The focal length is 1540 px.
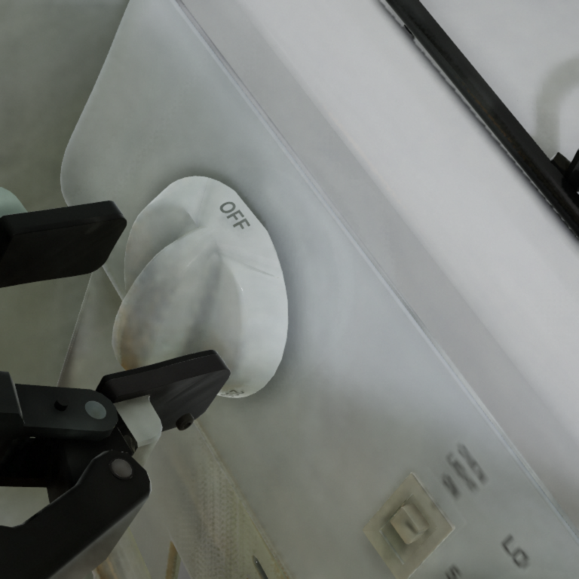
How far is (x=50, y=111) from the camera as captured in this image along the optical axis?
1.817ft

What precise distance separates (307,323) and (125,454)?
86 millimetres

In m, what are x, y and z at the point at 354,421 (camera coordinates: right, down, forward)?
(0.017, 0.035, 0.402)

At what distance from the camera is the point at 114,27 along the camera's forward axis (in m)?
0.537

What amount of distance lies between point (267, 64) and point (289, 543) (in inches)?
5.20

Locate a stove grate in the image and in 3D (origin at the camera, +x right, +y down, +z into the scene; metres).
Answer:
(553, 182), at (0.064, -0.026, 0.373)

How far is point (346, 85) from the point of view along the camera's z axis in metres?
0.387

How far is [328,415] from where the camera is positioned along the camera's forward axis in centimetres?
40.9

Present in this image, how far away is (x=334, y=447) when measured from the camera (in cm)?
40.9

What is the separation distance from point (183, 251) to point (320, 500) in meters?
0.079

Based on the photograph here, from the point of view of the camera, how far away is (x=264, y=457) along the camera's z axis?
431 mm

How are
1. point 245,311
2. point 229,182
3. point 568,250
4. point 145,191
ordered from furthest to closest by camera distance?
1. point 145,191
2. point 229,182
3. point 245,311
4. point 568,250

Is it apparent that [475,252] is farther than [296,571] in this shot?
No

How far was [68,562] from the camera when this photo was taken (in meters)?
0.314

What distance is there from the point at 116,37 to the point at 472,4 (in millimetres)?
104

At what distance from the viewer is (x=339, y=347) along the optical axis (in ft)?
1.318

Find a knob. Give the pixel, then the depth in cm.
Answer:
(219, 286), 39.8 cm

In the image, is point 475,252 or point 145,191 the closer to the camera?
point 475,252

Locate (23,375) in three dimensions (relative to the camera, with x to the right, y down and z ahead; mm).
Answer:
(-122, 40, 711)
